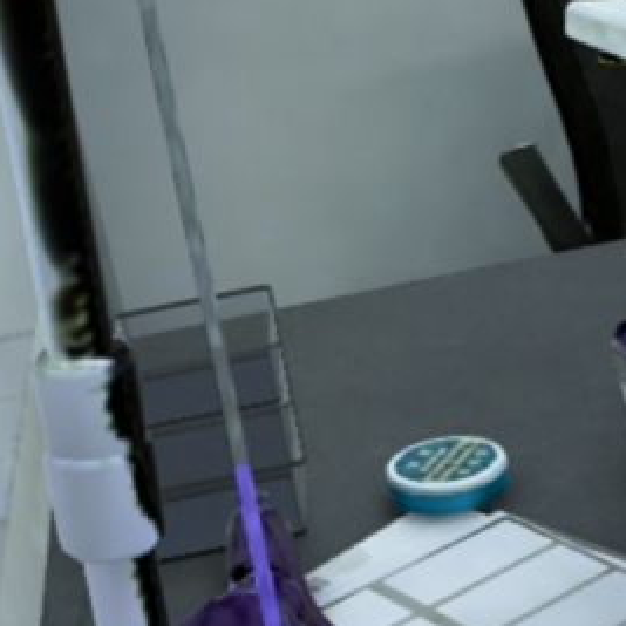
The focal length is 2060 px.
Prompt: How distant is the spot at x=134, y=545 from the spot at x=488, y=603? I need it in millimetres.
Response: 466 millimetres

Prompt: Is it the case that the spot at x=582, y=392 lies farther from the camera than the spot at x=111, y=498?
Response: Yes

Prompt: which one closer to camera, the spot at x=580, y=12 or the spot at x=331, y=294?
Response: The spot at x=580, y=12

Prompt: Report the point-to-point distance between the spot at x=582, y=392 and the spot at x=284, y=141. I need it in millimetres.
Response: 1501 millimetres

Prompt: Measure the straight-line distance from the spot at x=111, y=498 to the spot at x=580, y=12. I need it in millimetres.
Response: 569 millimetres

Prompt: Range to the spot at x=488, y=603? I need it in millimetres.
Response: 1172 millimetres

